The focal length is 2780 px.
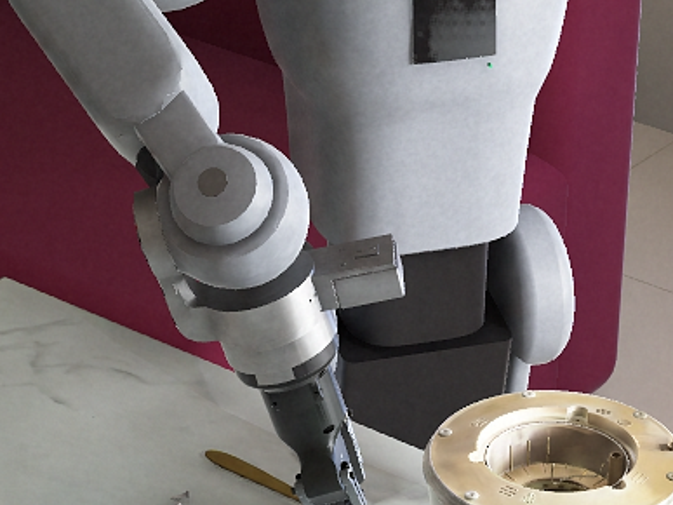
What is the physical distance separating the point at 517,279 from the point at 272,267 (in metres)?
0.708

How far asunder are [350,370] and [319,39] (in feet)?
1.022

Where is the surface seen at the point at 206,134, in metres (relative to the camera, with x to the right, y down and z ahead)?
(-0.080, -0.072, 1.705)

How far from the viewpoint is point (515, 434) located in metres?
2.053

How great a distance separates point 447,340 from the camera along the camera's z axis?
239.2cm

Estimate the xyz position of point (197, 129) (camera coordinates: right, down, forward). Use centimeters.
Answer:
(-8.6, -7.5, 170.7)

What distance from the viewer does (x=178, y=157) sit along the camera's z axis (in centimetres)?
170.3

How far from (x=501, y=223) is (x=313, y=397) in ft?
1.939

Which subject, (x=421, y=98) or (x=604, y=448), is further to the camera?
(x=421, y=98)

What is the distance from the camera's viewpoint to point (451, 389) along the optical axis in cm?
241.3

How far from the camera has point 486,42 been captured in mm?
2219

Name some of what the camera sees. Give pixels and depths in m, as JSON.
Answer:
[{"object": "brown table knife", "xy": [223, 460], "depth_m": 2.177}]

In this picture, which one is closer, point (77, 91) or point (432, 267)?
point (77, 91)

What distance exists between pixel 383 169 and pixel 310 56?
115 mm

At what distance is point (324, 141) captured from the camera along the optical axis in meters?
2.280

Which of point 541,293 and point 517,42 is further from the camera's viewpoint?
point 541,293

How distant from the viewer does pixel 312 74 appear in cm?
223.4

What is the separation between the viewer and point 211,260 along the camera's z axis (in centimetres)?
169.5
